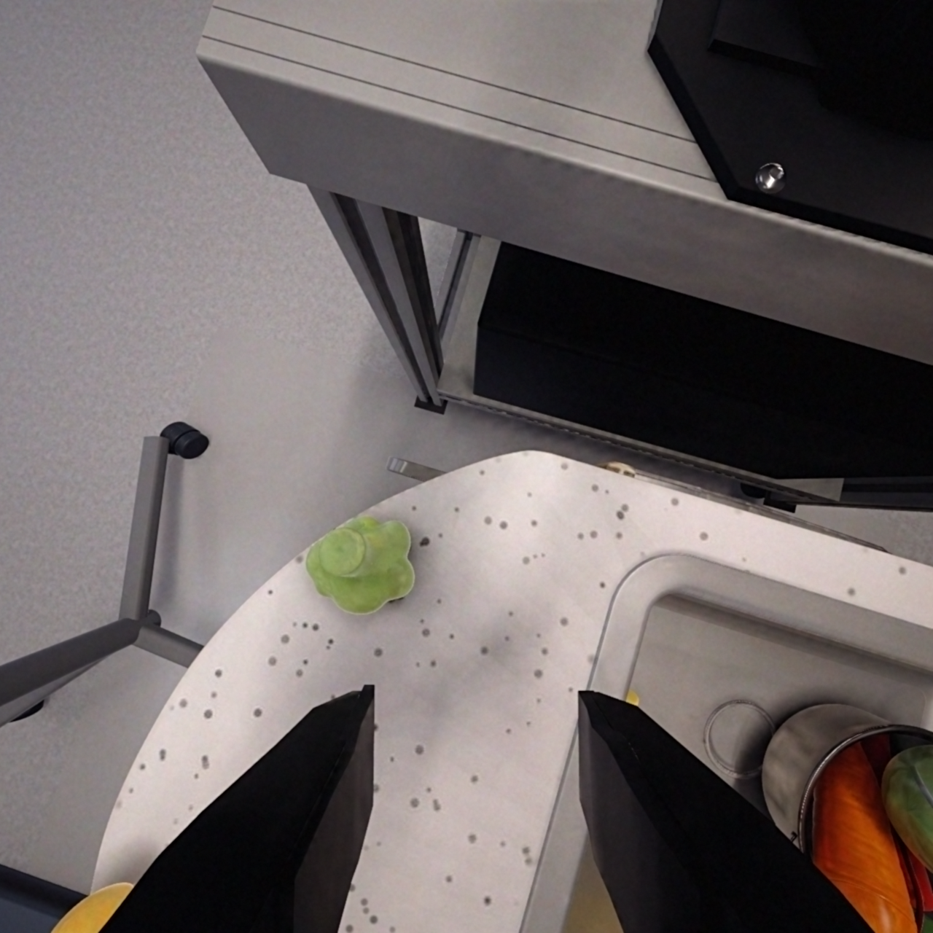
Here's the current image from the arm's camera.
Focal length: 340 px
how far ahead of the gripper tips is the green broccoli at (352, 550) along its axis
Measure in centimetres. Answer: Approx. 1.9 cm
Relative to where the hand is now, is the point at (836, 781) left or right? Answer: Right
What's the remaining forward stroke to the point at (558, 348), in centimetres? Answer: Approx. 19.8 cm
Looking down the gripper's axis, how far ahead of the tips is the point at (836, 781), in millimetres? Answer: Approx. 99 mm
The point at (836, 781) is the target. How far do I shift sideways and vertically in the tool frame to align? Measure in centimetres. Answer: Right 18.4 cm, down 9.1 cm
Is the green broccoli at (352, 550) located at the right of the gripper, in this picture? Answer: No
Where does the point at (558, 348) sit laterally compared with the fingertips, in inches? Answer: Right 2.9 in
